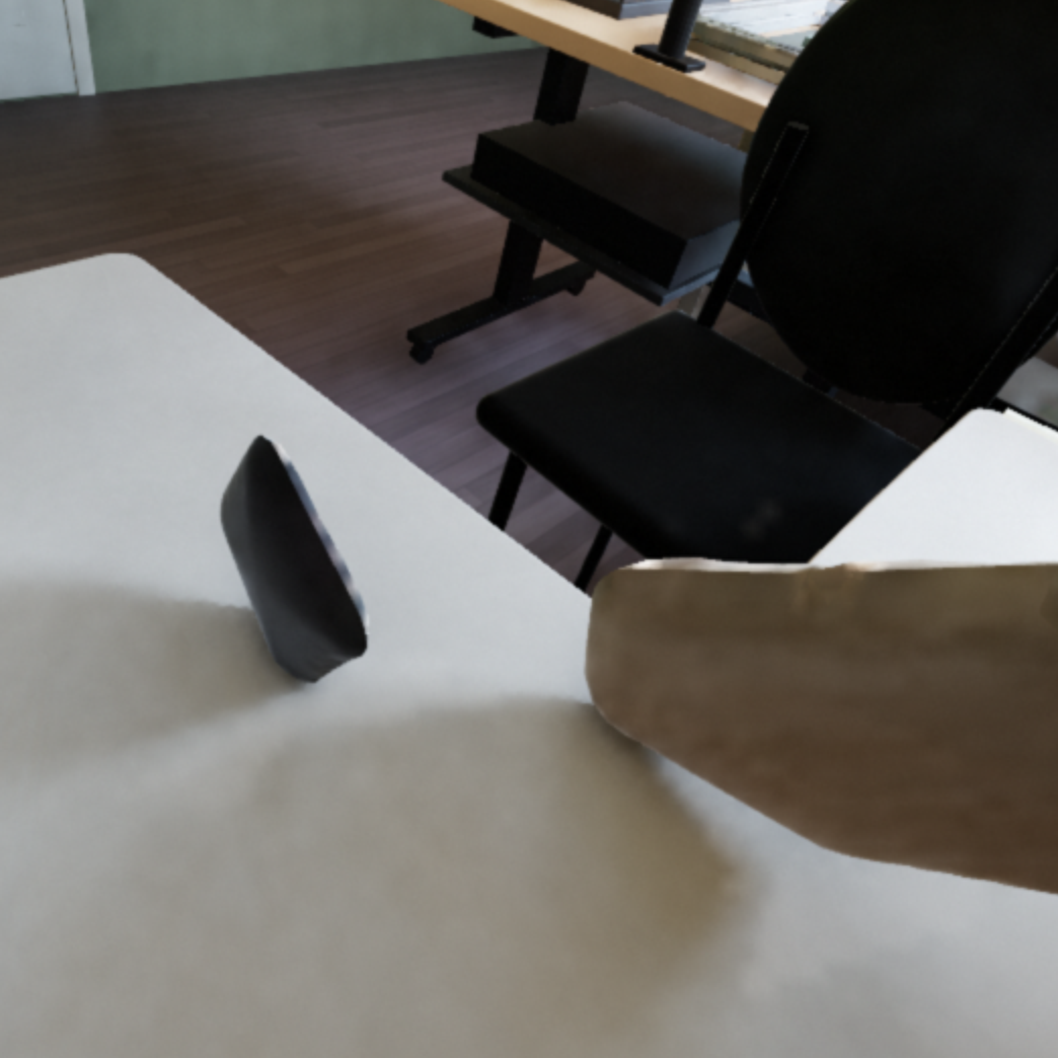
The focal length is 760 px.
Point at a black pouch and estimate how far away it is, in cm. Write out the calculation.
Pixel: (300, 570)
Edge pixels: (237, 466), (337, 666)
Apparent size = √((337 - 237)² + (666 - 466)²) = 224 px
Actual size ≈ 9.7 cm
Distance from the camera = focal length · actual size / apparent size = 760 · 9.7 / 224 = 32.9 cm
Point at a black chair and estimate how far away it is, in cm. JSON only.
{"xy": [984, 104], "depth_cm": 65.7}
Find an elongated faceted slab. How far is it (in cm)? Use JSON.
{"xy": [929, 730], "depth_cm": 25.5}
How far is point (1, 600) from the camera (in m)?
0.382
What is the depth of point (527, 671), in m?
0.393
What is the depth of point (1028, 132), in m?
0.642
